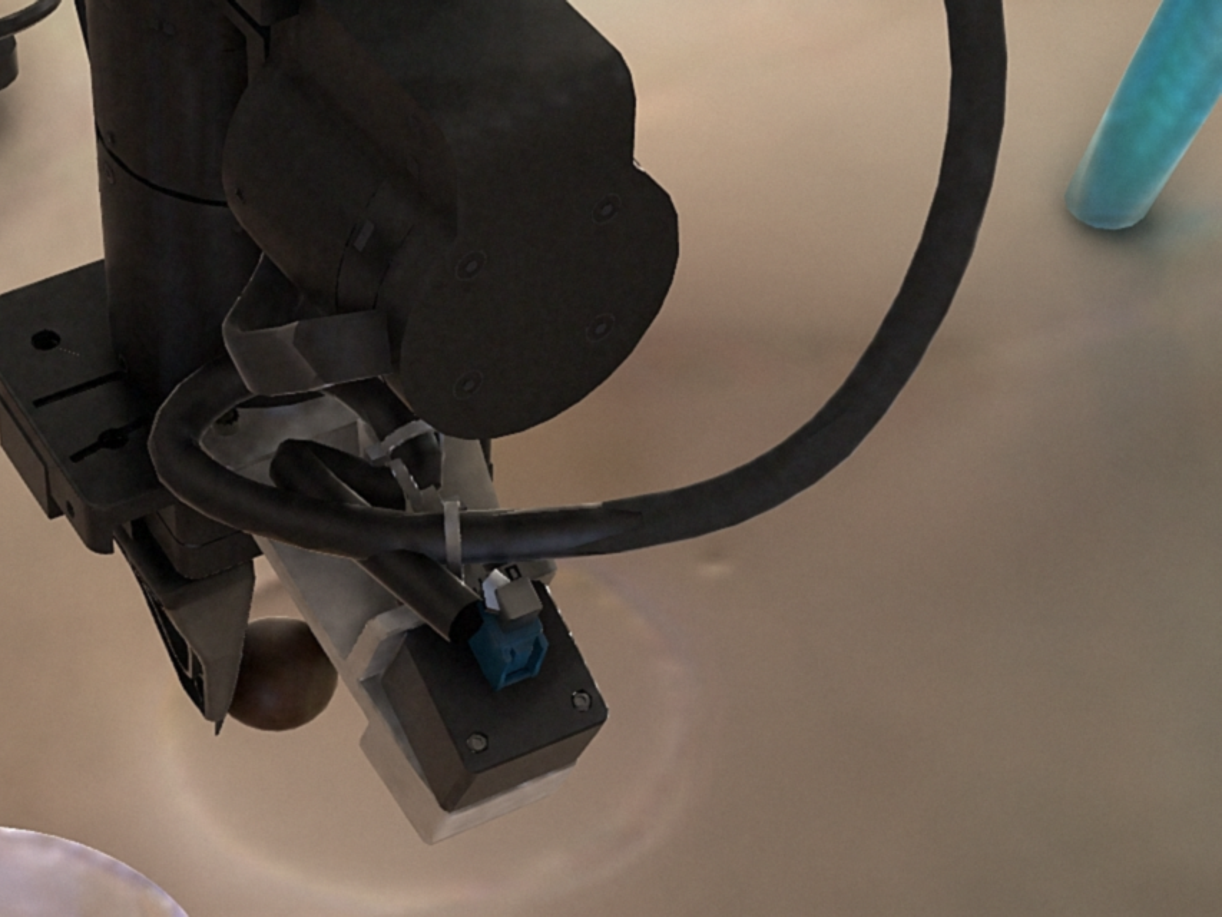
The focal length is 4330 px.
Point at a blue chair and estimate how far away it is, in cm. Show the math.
Location: (1131, 164)
Opposite edges: (1114, 92), (1197, 133)
Size in the image = sqrt((1197 - 1114)**2 + (133 - 92)**2) = 93 px
Actual size ~ 2.4 cm
Distance from the camera = focal length * actual size / size in the image = 4330 * 2.4 / 93 = 111.7 cm
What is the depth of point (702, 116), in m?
1.202
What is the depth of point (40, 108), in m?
1.198
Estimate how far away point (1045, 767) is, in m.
1.033
